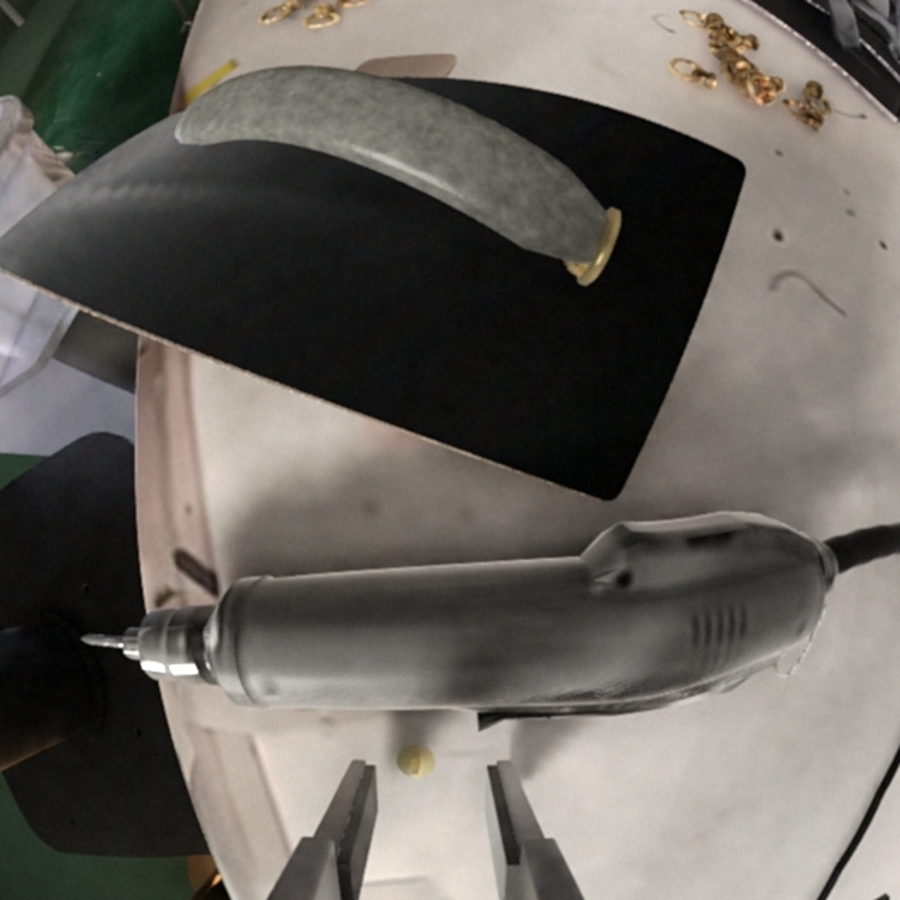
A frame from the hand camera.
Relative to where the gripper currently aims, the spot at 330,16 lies 5.2 centimeters to the left and 33.0 centimeters up.
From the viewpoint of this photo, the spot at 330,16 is 15.6 centimeters away.
